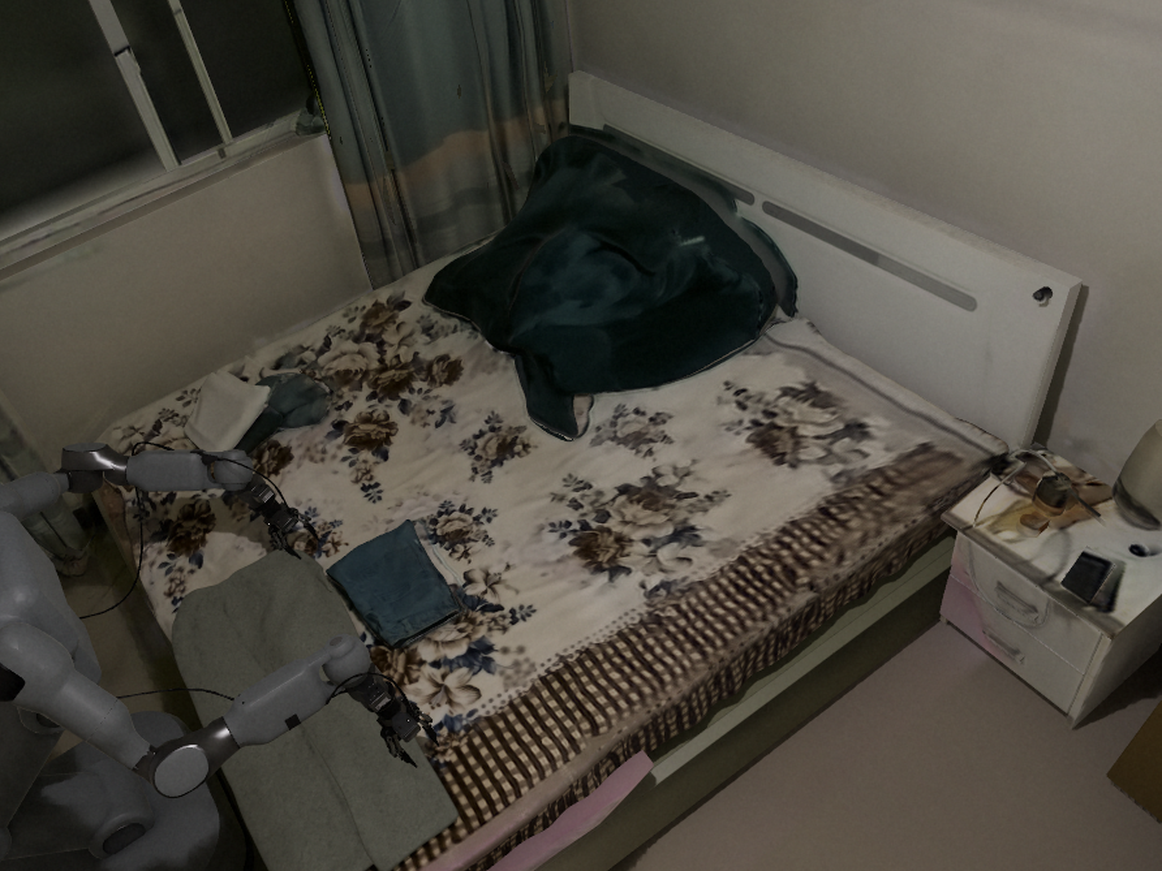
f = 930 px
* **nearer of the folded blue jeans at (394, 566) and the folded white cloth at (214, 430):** The folded blue jeans
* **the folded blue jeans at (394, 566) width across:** 0.23 m
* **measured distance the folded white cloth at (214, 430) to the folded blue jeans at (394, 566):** 0.80 m
